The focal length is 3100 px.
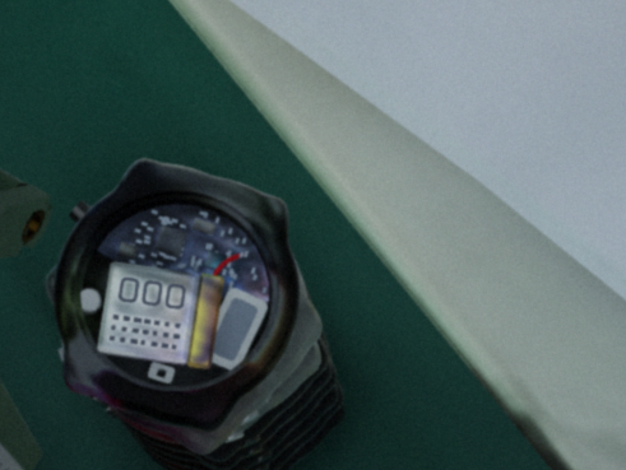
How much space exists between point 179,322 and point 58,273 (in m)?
0.02

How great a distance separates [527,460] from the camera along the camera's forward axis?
65.0 centimetres

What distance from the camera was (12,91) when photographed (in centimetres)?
66.5

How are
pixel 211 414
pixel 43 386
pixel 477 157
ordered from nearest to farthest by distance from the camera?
pixel 211 414, pixel 477 157, pixel 43 386

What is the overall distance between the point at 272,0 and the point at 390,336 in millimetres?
86

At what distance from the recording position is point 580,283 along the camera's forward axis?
0.66 m

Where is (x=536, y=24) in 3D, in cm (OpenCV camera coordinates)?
(4.4, -4.2, 61.2)

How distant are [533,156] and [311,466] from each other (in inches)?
3.48

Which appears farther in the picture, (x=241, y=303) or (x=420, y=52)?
(x=420, y=52)

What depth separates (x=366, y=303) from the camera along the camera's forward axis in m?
0.66

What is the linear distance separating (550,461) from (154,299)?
11.9cm

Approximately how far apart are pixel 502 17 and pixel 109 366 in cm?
11.1

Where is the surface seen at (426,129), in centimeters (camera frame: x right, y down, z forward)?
(2.2, -2.1, 60.5)

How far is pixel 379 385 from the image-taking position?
65.3 cm

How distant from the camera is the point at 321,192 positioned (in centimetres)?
66.2

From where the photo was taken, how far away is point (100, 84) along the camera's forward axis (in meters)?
0.67

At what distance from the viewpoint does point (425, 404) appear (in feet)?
2.14

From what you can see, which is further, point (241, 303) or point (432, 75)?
point (432, 75)

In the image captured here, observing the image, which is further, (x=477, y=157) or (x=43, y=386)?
(x=43, y=386)

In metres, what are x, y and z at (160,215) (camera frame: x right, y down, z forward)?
(-0.028, -0.004, 0.574)

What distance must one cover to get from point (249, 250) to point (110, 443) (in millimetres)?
91

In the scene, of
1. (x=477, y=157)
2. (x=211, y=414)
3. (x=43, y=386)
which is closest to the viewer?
(x=211, y=414)

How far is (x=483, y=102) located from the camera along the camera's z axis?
1.993 feet
